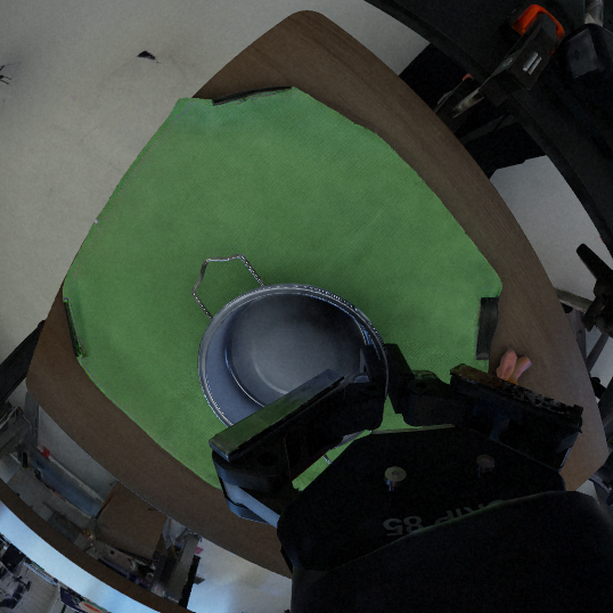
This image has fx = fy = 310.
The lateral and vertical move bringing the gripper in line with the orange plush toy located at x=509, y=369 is 0.12 m right and 0.03 m down.
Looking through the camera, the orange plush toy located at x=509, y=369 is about 0.21 m away.
